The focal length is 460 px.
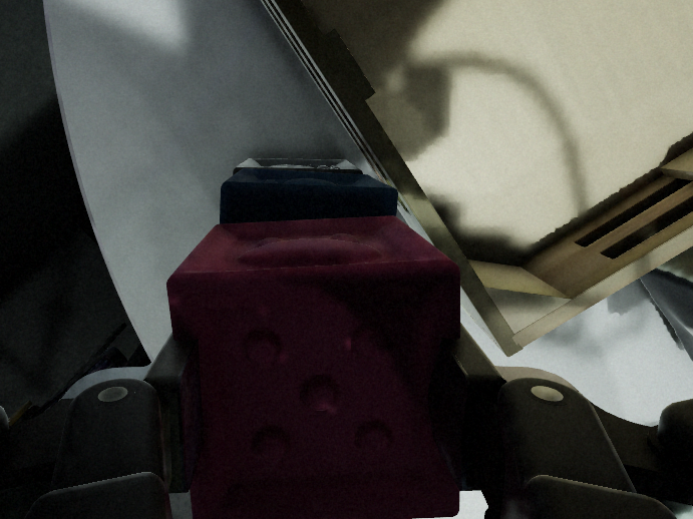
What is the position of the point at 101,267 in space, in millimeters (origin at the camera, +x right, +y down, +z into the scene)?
(-556, 16, 973)

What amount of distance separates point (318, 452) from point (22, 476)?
2.21 inches

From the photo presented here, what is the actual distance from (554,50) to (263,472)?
235mm

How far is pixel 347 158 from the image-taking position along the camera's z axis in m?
0.24

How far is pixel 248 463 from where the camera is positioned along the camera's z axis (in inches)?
3.78

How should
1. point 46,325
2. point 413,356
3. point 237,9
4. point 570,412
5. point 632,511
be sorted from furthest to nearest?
1. point 46,325
2. point 237,9
3. point 413,356
4. point 570,412
5. point 632,511

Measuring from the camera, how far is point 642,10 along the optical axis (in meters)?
0.23

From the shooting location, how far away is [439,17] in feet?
0.73

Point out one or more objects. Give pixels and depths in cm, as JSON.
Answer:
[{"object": "dark magenta cube", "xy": [364, 345], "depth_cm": 9.0}]

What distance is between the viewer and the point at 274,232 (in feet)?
0.41

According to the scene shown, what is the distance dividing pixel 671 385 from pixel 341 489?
283 mm

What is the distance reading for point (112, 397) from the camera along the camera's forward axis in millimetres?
61

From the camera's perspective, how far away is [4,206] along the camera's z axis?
2.977 feet

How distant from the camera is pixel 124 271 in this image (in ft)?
0.80

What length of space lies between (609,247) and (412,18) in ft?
0.48

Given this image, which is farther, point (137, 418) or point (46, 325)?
point (46, 325)

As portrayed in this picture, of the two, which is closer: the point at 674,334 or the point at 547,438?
the point at 547,438

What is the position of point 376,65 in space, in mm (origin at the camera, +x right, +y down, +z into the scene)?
(14, -98, 225)
